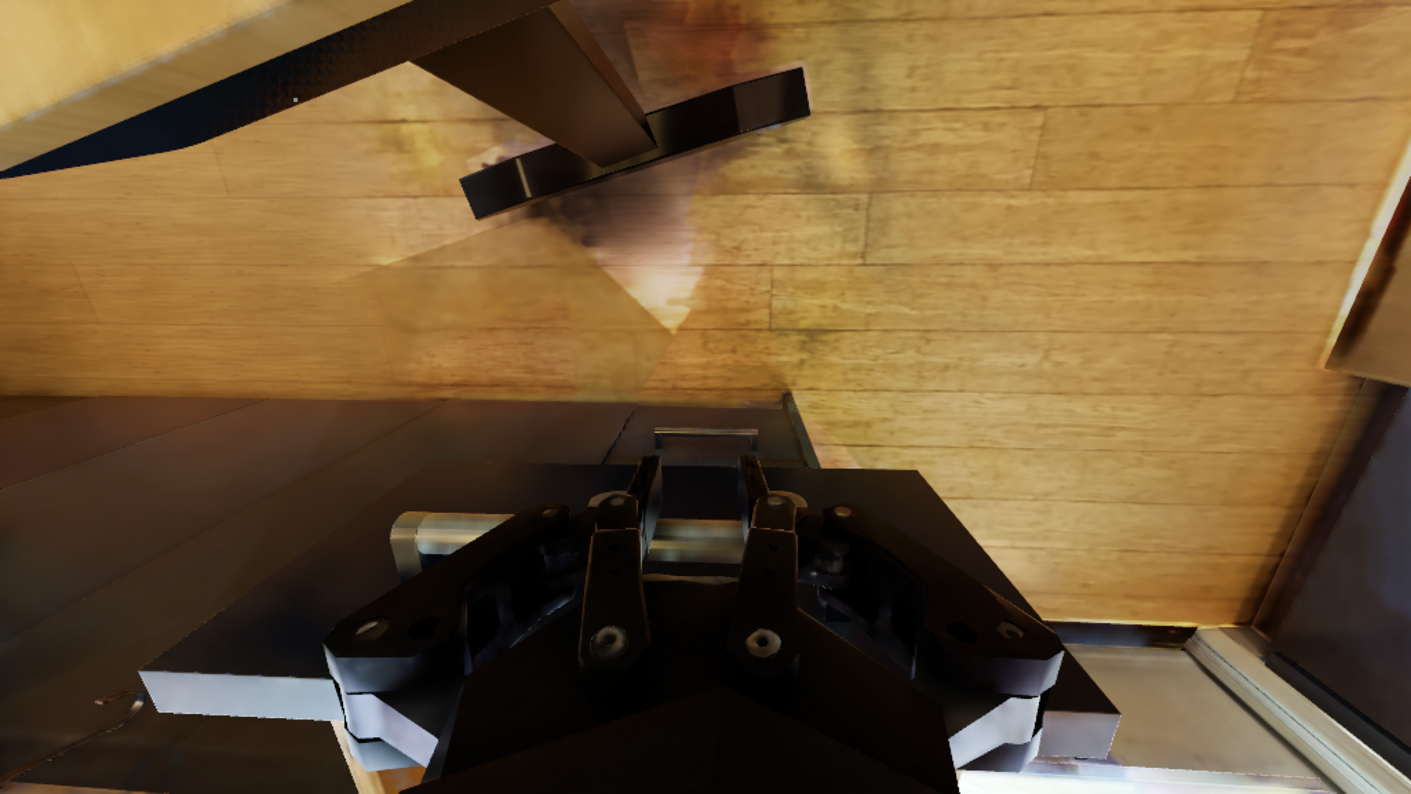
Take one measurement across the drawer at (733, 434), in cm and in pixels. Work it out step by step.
Actual size ≈ 31.5 cm
Edges: (624, 429), (797, 437)
Size in the image = √((797 - 624)² + (437 - 429)²) = 173 px
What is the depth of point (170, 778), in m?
0.28
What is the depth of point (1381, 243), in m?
0.82
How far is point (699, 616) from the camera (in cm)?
8.9
